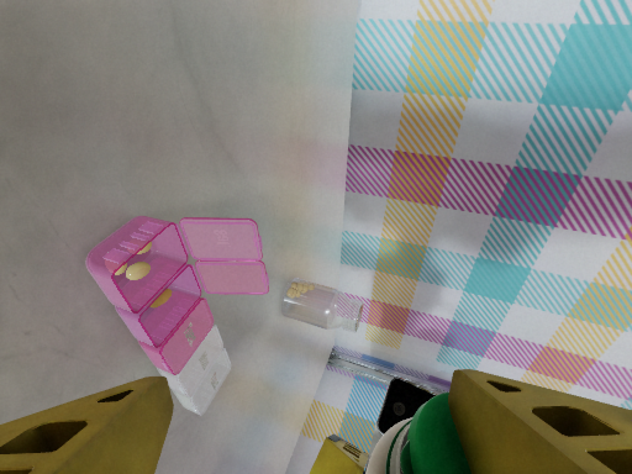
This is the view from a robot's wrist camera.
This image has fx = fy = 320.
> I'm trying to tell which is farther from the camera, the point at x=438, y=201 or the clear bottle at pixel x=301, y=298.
the point at x=438, y=201
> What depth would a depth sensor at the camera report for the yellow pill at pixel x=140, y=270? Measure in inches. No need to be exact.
~6in
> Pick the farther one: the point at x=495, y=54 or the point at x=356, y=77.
the point at x=356, y=77
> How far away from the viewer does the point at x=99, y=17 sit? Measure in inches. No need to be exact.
~5in
